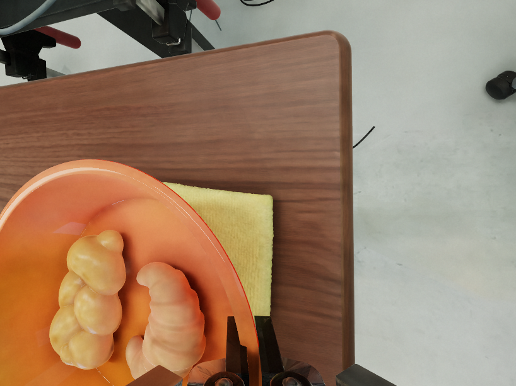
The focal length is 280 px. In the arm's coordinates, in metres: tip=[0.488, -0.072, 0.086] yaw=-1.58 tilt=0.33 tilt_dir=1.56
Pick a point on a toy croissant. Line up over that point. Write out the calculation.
Toy croissant: pixel (170, 329)
Spot straight below the gripper: (278, 278)
Gap right in the image ≈ -0.038 m
Gap up in the image ≈ -0.001 m
Image right, in the arm's axes = (cos(yaw), sin(yaw)) = (cos(-1.58), sin(-1.58)) = (-0.009, -1.000)
Image up, in the arm's axes = (-sin(yaw), cos(yaw)) = (1.000, -0.009)
Move = gap right × image right + gap up × image up = -0.038 × (-0.009, -1.000) + (-0.001) × (1.000, -0.009) = (-0.001, 0.038) m
Target = tip + move = (0.488, -0.072) + (-0.001, 0.038) = (0.487, -0.034) m
Distance to move = √((-0.001)² + 0.038²) = 0.038 m
Lined up already (within 0.02 m)? 0.038 ≥ 0.02, so no
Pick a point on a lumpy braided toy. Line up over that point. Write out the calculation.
Lumpy braided toy: pixel (78, 337)
Spot straight below the gripper: (278, 278)
Gap right in the image ≈ -0.095 m
Gap up in the image ≈ -0.017 m
Image right, in the arm's axes = (cos(yaw), sin(yaw)) = (cos(-1.58), sin(-1.58)) = (-0.009, -1.000)
Image up, in the arm's axes = (-sin(yaw), cos(yaw)) = (1.000, -0.009)
Move = gap right × image right + gap up × image up = -0.095 × (-0.009, -1.000) + (-0.017) × (1.000, -0.009) = (-0.016, 0.095) m
Target = tip + move = (0.488, -0.072) + (-0.016, 0.095) = (0.472, 0.023) m
Distance to move = √((-0.016)² + 0.095²) = 0.096 m
Lined up already (within 0.02 m)? 0.096 ≥ 0.02, so no
